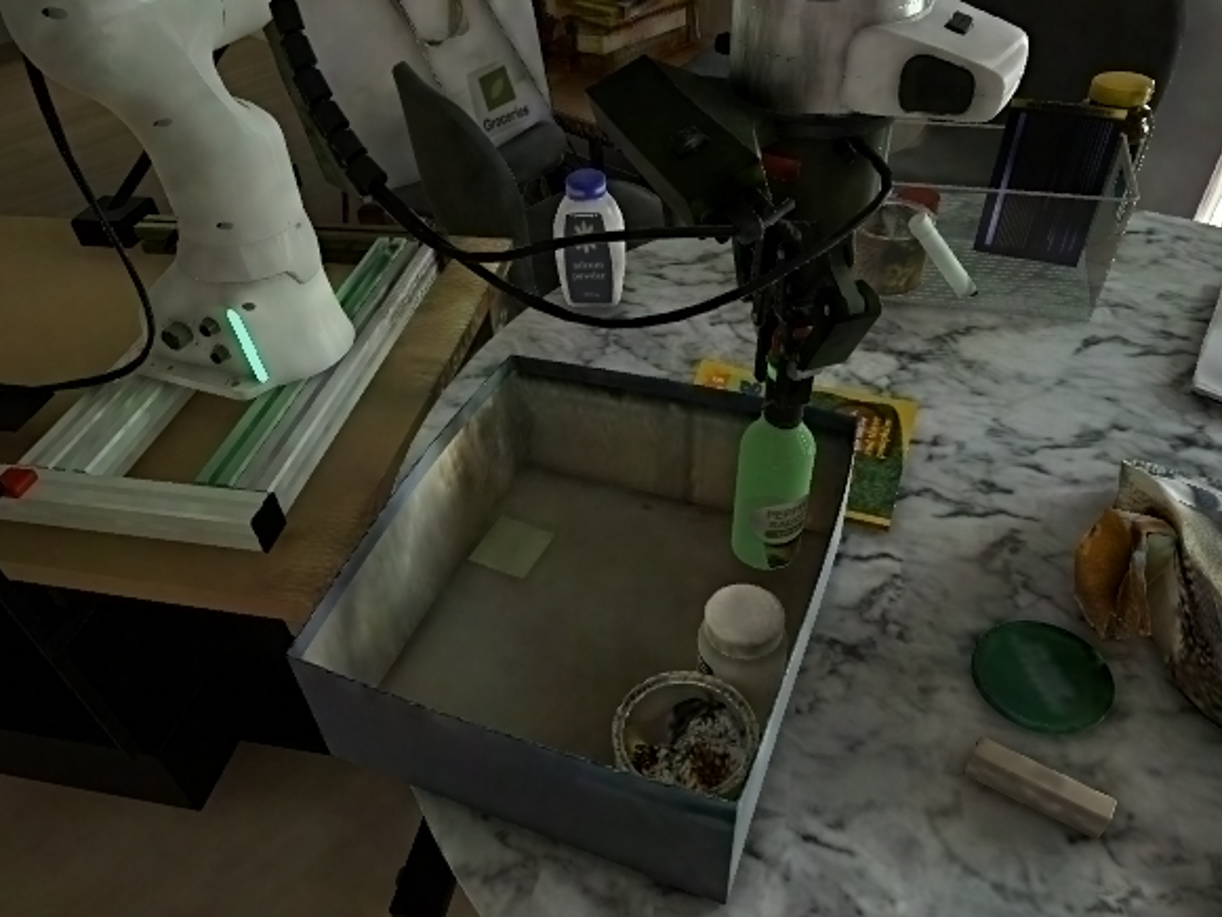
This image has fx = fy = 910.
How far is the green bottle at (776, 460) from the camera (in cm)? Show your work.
Real size: about 4.8 cm
Edges: (738, 455), (812, 466)
Size in the image = sqrt((812 - 738)^2 + (466 - 455)^2) = 75 px
Depth = focal length * real size / size in the image = 910 * 4.8 / 75 = 58.2 cm
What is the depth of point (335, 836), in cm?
134.6
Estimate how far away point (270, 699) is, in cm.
142.0
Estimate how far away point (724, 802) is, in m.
0.428
